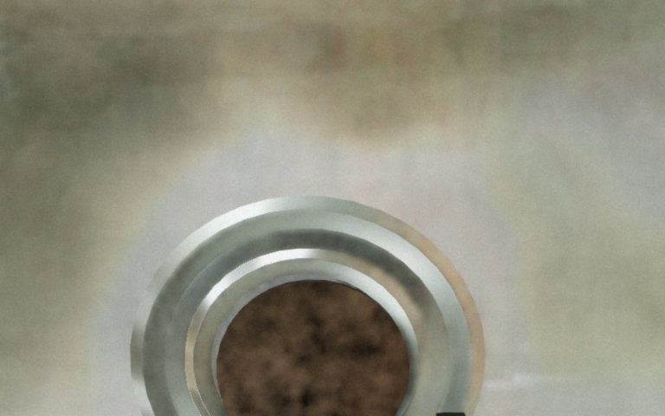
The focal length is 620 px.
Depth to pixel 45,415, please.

About 0.198 m.

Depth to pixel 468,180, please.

About 0.190 m.

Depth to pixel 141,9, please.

About 0.179 m.

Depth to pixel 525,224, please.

About 0.192 m.

